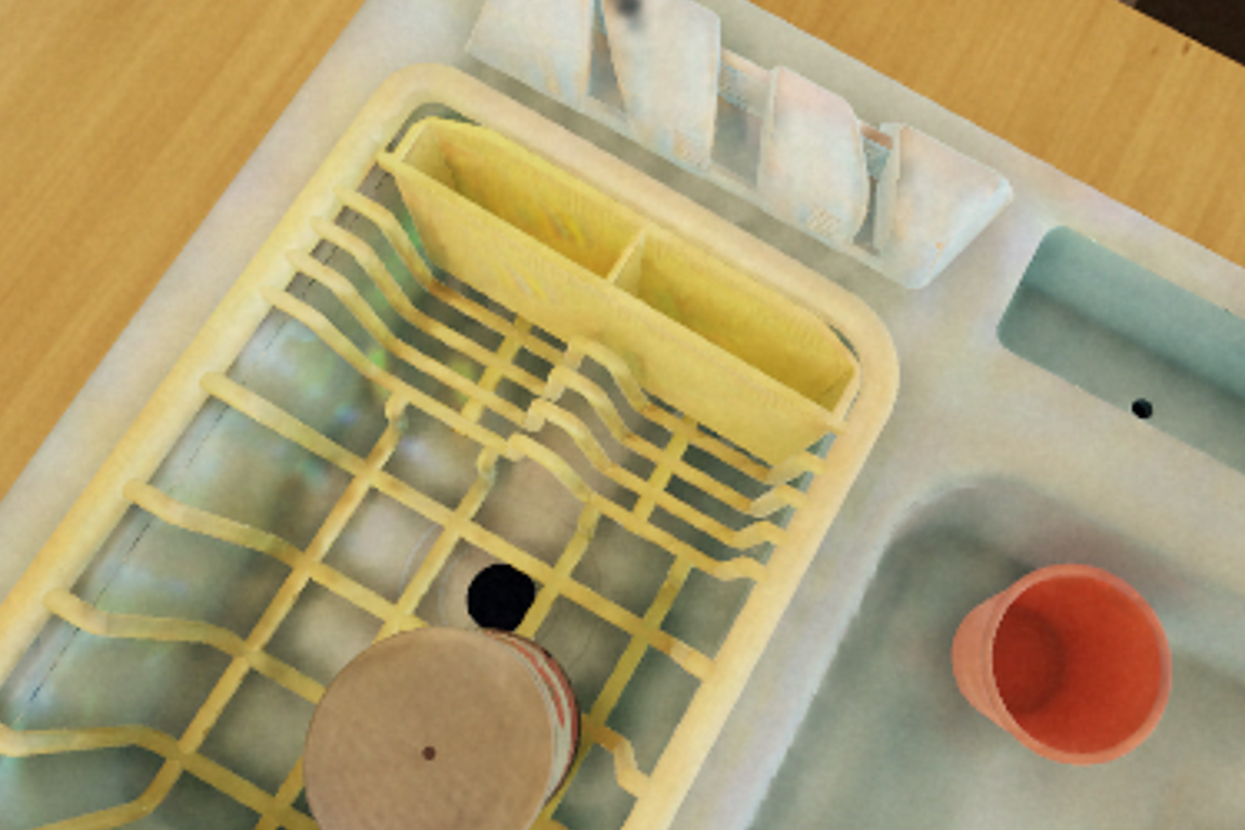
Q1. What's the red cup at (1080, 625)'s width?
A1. 4.3cm or so.

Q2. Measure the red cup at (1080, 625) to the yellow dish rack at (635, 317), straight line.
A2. ~13.4cm

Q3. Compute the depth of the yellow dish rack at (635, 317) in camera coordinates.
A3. Maybe 24.6cm.

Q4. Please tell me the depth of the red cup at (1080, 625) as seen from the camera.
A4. It's about 28.3cm away.

